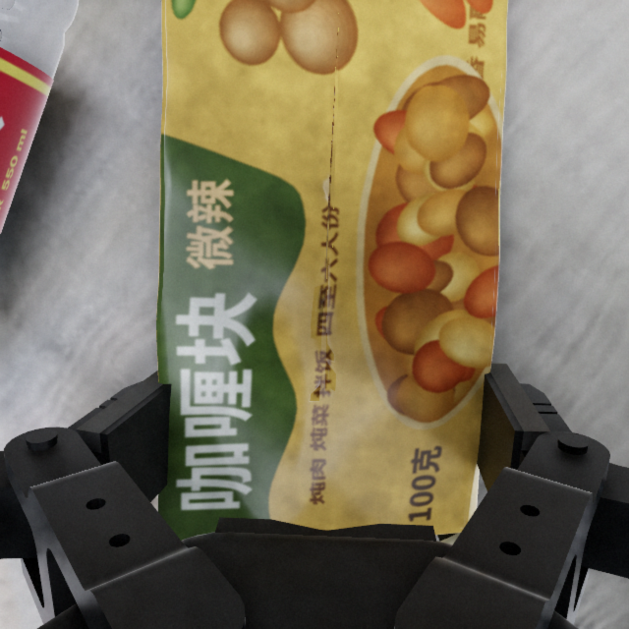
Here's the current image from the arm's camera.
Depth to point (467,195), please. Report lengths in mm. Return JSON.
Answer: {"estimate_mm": 135}
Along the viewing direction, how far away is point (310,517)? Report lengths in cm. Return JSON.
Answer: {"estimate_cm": 13.9}
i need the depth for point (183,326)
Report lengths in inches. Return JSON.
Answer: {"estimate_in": 5.2}
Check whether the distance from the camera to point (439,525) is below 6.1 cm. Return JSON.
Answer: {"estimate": false}
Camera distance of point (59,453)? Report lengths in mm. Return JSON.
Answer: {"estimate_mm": 103}
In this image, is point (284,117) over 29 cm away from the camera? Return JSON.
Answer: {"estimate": false}
